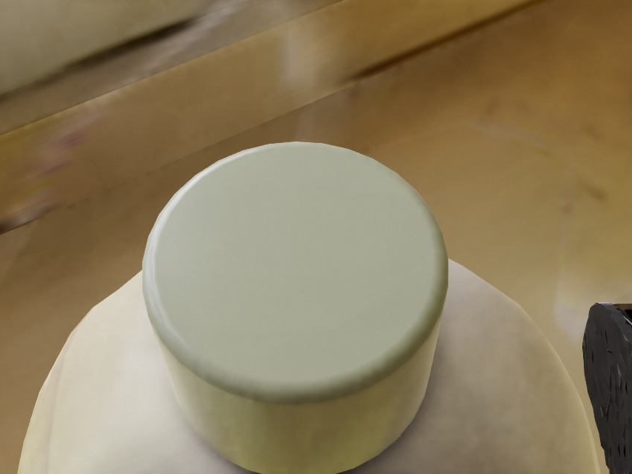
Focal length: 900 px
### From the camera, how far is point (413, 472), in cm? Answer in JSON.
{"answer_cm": 11.9}

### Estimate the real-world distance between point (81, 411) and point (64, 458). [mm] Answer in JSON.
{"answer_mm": 8}

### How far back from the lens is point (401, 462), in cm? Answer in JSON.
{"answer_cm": 11.9}

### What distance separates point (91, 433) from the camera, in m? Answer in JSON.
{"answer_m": 0.127}

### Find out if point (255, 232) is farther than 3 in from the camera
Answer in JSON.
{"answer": true}

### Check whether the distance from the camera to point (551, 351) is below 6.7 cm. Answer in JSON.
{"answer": false}

